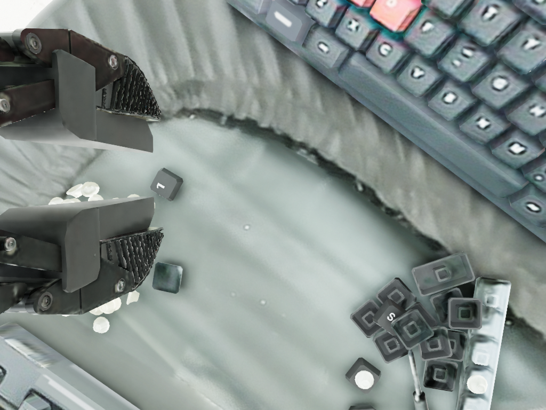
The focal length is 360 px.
### how far between the spot at pixel <529, 53> and the dark grey keycap at <170, 186>
In cm, please.
18.7 centimeters

### How much farther off is the spot at pixel <452, 101> than the spot at pixel <529, 53>, in cm?
2.9 centimeters

### Compute the depth of the loose keycap at <460, 266> in camera coordinates. In cm, please.
20.5 centimeters

### How far into the scene is the dark grey keycap at <170, 186>, counting from the camera, in cm?
21.8 centimeters

